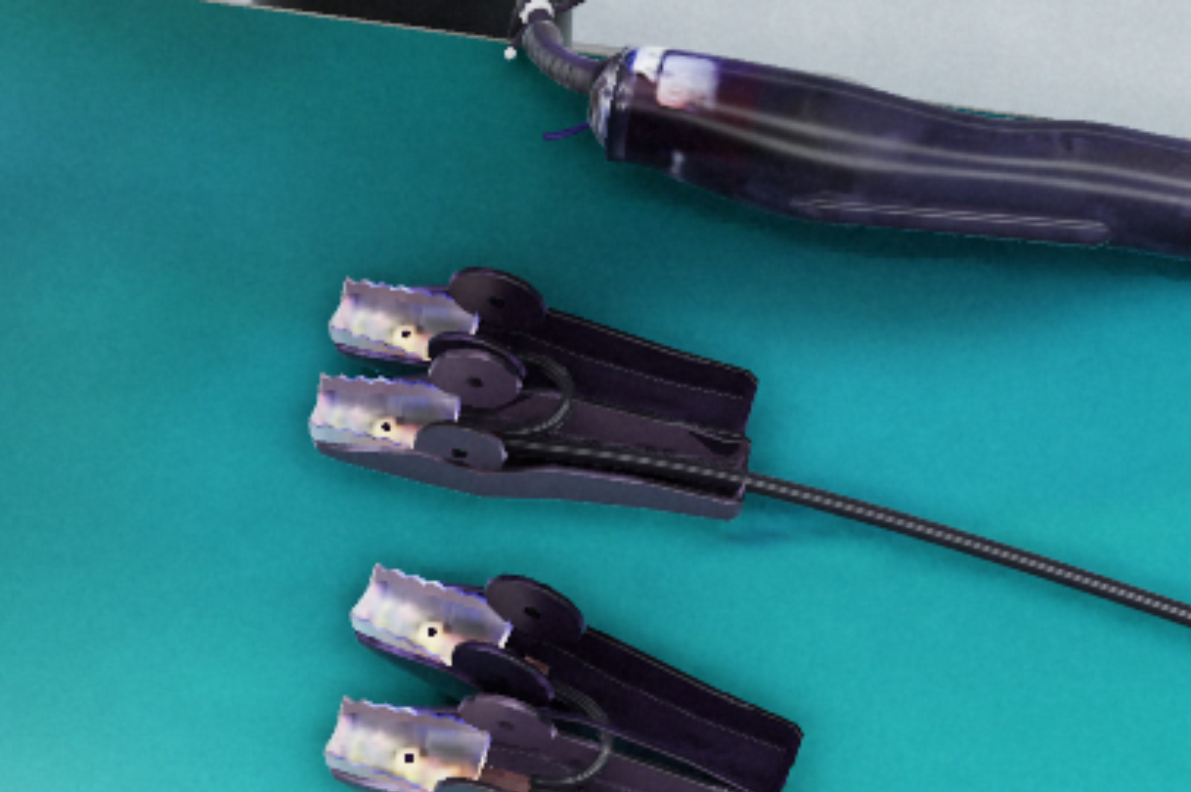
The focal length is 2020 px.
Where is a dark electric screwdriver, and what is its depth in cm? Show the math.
Position in the image: (673, 124)
Opposite edges: (944, 234), (967, 111)
Apparent span = sqrt((967 - 944)^2 + (234 - 111)^2) = 125 px
Actual span ≈ 3.4 cm
Depth = focal length * actual span / apparent span = 2020 * 3.4 / 125 = 54.9 cm
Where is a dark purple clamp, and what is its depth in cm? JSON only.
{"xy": [620, 423], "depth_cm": 54.0}
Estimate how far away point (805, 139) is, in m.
0.554
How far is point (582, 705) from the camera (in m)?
0.501
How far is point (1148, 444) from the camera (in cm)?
54.6
